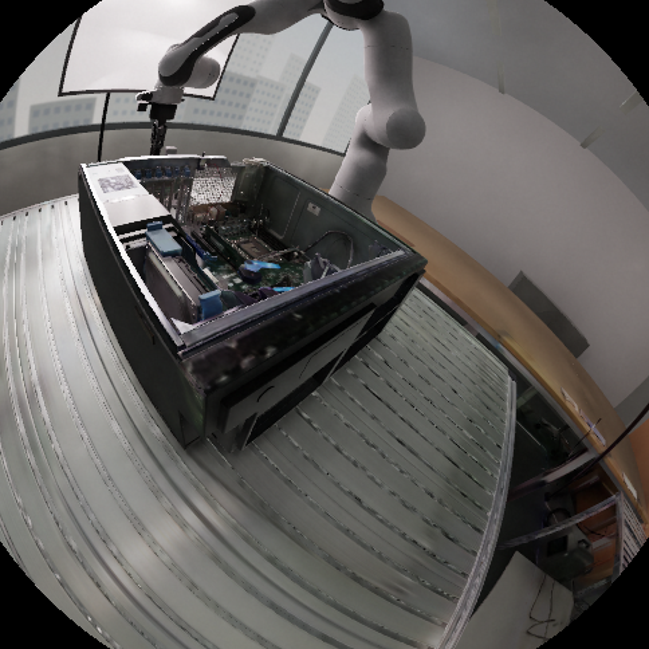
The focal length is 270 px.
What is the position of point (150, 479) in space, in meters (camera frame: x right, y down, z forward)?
(-0.182, 0.163, 0.208)

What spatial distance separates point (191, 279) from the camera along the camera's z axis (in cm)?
18.5

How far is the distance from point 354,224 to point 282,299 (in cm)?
33.3

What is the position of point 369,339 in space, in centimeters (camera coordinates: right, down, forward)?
(7.8, 2.7, 46.2)

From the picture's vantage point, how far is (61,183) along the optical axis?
1206mm

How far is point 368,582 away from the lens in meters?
0.20

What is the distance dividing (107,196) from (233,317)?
24.5cm

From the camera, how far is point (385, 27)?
0.29 meters

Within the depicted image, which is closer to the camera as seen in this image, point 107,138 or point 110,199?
point 110,199

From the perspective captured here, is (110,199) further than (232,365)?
Yes

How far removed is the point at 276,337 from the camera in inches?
6.66

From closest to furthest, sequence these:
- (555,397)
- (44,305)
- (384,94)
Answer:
(44,305), (384,94), (555,397)

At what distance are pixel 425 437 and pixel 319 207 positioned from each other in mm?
468

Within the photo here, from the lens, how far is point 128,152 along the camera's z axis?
5.114 feet

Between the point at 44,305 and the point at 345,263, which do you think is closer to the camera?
the point at 44,305

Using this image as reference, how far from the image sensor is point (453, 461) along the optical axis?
1.206ft

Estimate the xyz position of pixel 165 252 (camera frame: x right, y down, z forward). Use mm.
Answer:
(-130, -58, 188)

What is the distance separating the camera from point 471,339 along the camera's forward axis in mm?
690

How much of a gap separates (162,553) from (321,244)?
56.1 cm

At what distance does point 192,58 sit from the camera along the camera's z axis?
310 millimetres

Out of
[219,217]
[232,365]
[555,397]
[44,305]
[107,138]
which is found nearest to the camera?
[232,365]

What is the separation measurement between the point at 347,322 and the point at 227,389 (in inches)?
5.06

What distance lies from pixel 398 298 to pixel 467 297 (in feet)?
3.07
